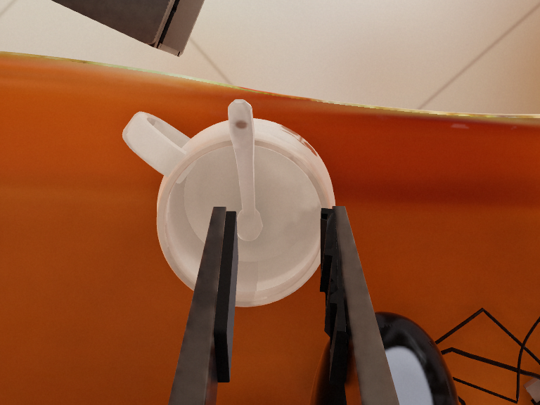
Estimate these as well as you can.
How far in the gripper's pointing direction does the white spoon near <243, 145> lie beyond the fingertips? I need it in millimetres. Around 72 mm.
is it lined up with point <276, 235> within 50 mm or not No.
Along the line the hand is pointing, how far ahead of the fingertips does the black cable near <518, 370> lie? I need it in millimetres. Around 54 mm.
